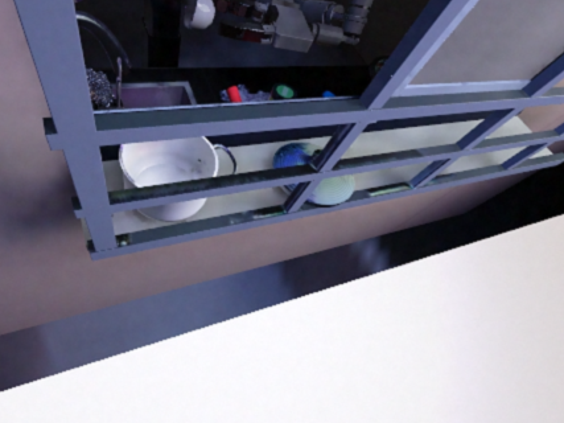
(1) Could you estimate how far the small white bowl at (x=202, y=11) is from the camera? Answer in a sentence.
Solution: The estimated depth of the small white bowl at (x=202, y=11) from the camera is 0.844 m.
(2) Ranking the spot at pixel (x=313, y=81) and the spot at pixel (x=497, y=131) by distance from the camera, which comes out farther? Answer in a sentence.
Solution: For the spot at pixel (x=313, y=81) versus the spot at pixel (x=497, y=131), the deeper object is the spot at pixel (x=313, y=81).
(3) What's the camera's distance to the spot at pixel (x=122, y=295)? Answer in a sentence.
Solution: The spot at pixel (x=122, y=295) has a depth from the camera of 1.247 m.
